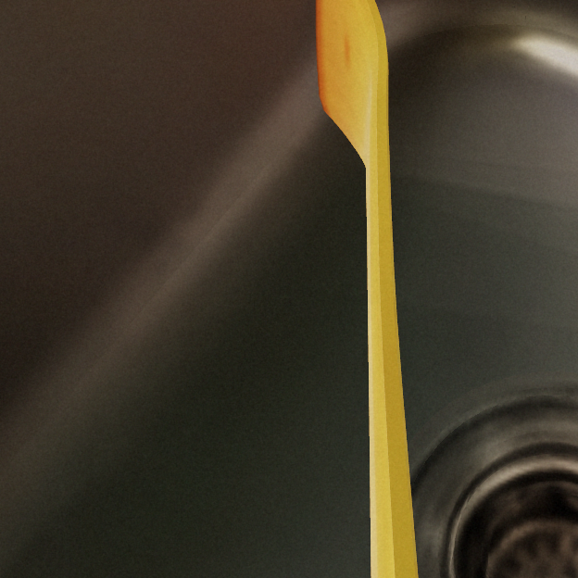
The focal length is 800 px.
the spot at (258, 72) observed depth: 12 inches.
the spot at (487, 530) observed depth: 11 inches.
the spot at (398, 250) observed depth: 12 inches.
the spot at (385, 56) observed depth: 9 inches.
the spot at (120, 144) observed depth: 11 inches.
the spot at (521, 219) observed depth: 12 inches.
